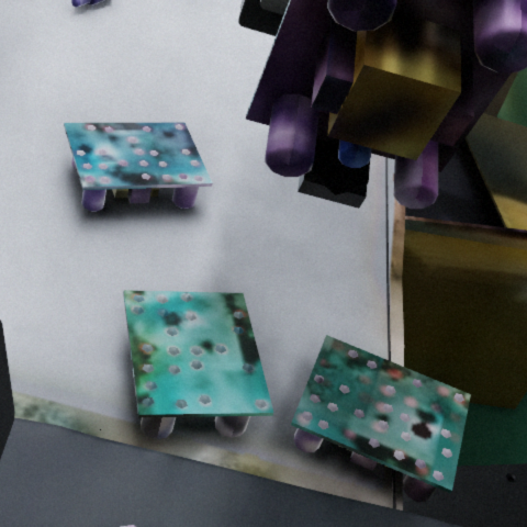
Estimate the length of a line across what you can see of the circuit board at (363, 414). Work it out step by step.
Physical span ≈ 5.2 cm
Edges: (304, 390), (458, 454)
Span in pixels = √((458 − 304)² + (454 − 390)²) = 167 px
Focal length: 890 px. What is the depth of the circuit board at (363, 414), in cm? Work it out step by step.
Depth = focal length × physical span ÷ span in pixels = 890 × 5.2 ÷ 167 = 27.7 cm
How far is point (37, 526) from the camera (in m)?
0.18
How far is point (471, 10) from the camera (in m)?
0.15
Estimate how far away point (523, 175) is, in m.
1.30
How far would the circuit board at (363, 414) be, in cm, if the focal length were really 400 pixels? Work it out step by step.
Depth = focal length × physical span ÷ span in pixels = 400 × 5.2 ÷ 167 = 12.5 cm
